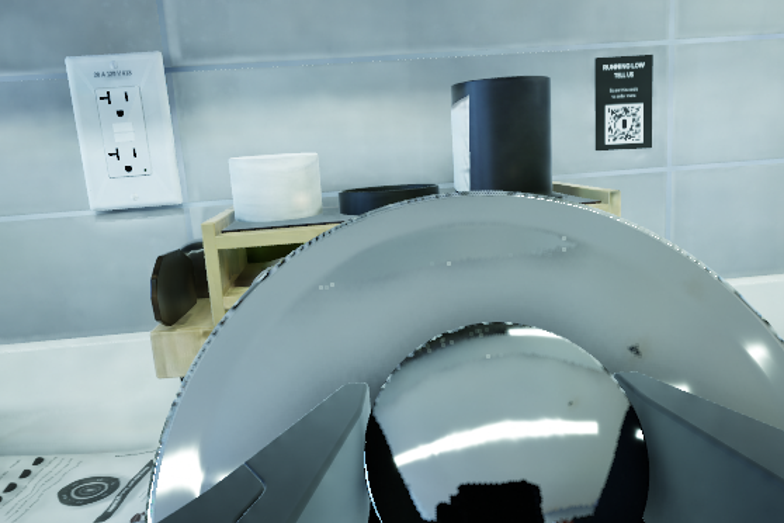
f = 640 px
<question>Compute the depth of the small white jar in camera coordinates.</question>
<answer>~424 millimeters</answer>
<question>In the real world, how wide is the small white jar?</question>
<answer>~60 millimeters</answer>
